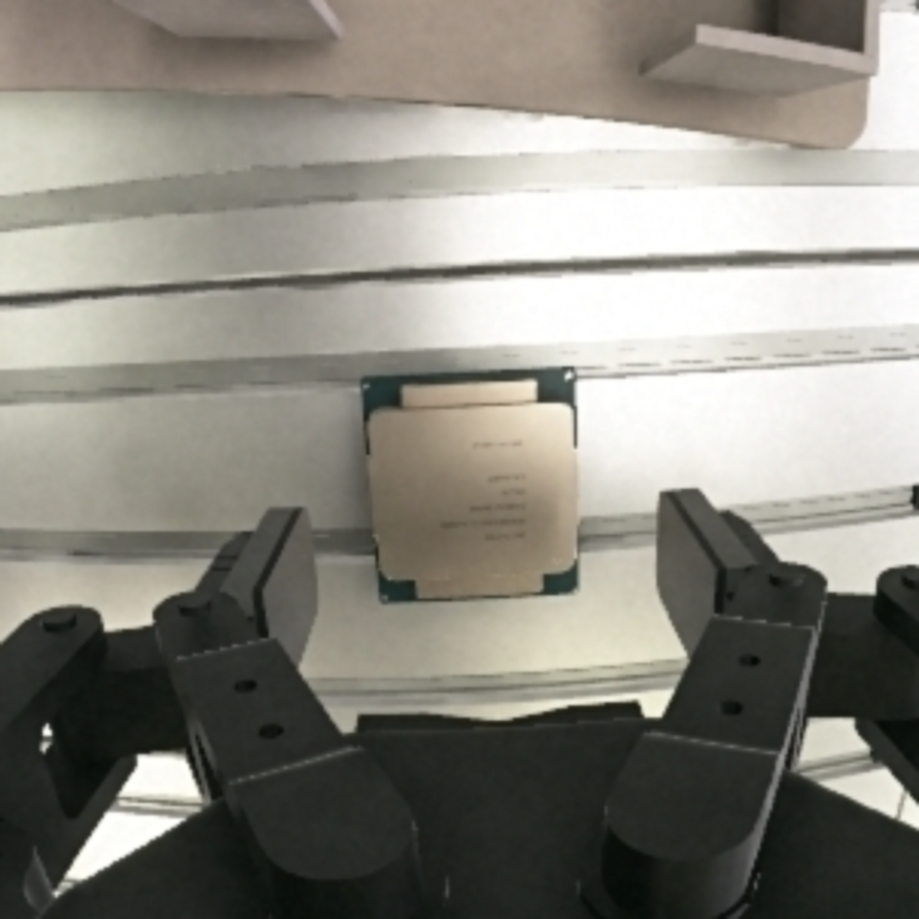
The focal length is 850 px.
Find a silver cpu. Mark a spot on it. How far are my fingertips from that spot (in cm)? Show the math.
Where the fingertips would meet: pixel (486, 551), depth: about 15.3 cm
Silver cpu: pixel (459, 447), depth: about 17.6 cm
Forward = object depth - fingertip depth = 17.6 - 15.3 = 2.3 cm
Right of the fingertips: about -0.5 cm
Down from the fingertips: about -1.6 cm
Total distance = sqrt(forward^2 + right^2 + down^2) = sqrt(2.3^2 + (-0.5)^2 + (-1.6)^2) = 2.8 cm
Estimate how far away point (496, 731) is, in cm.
8.2
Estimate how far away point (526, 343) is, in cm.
18.0
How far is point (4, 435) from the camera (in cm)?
18.0
